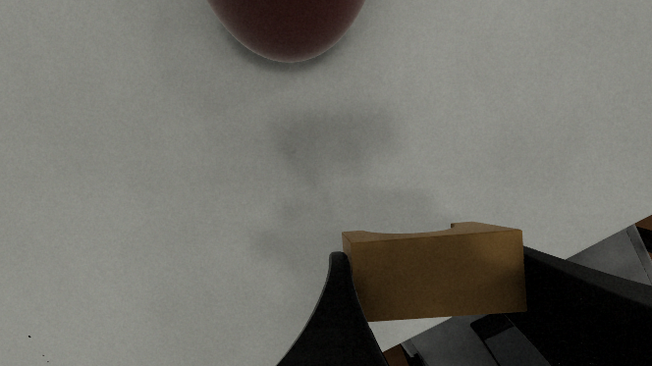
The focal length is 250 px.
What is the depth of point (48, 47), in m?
0.18
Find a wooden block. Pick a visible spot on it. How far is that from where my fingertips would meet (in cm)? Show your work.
Where the fingertips would meet: pixel (413, 263), depth ≈ 10.9 cm
Wooden block: pixel (492, 255), depth ≈ 8.7 cm
Ahead = object depth - fingertip depth = 8.7 - 10.9 = -2.2 cm
Right of the fingertips ≈ 1.7 cm
Down from the fingertips ≈ -0.8 cm
Straight-line distance = √(ahead² + right² + down²) = √((-2.2)² + 1.7² + (-0.8)²) = 2.9 cm
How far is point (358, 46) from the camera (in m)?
0.17
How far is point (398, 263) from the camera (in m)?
0.09
